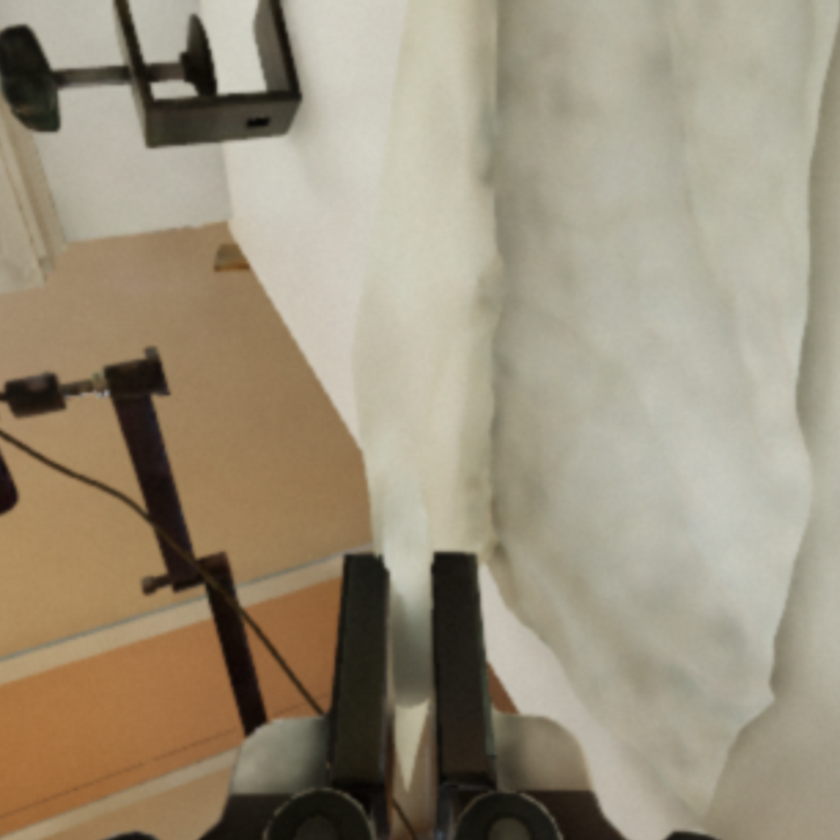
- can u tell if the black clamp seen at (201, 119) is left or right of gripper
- Should be left.
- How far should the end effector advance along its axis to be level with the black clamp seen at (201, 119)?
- That'd be 270mm.
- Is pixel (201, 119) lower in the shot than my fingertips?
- No.
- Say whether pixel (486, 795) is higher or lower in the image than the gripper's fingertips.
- In the image, pixel (486, 795) appears lower than the gripper's fingertips.
